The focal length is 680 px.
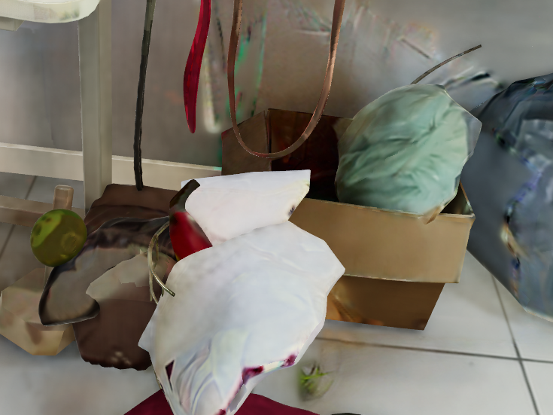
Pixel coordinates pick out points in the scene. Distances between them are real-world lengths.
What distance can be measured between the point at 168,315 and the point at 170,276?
5.8 centimetres

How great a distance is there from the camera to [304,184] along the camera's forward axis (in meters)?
0.981

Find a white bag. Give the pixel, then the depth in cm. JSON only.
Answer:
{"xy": [243, 286], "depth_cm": 81.9}

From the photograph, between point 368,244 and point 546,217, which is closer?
point 368,244

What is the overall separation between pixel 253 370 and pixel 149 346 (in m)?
0.197

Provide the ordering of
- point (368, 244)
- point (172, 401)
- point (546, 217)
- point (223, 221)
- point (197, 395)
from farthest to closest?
1. point (546, 217)
2. point (368, 244)
3. point (223, 221)
4. point (172, 401)
5. point (197, 395)

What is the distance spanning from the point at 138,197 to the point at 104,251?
13.0cm

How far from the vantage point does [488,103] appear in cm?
130.6

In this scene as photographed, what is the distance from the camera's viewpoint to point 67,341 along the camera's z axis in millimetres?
1064

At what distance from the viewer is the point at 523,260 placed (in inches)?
48.48

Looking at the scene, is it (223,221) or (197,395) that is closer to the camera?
(197,395)

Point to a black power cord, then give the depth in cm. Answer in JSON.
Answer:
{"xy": [149, 5], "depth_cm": 82.5}

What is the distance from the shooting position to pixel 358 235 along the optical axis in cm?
105.6

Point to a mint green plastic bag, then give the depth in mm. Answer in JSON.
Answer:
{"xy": [375, 169], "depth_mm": 1099}

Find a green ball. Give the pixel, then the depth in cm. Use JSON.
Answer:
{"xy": [68, 237], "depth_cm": 96.4}

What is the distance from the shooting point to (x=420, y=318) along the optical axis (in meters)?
1.215

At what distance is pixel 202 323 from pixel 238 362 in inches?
3.54

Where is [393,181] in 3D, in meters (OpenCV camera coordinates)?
(0.183, -0.041, 1.089)

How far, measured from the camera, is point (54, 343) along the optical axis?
3.412 ft

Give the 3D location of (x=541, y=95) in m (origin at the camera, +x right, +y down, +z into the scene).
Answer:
(0.474, -0.201, 1.248)

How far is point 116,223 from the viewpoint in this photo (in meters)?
1.005
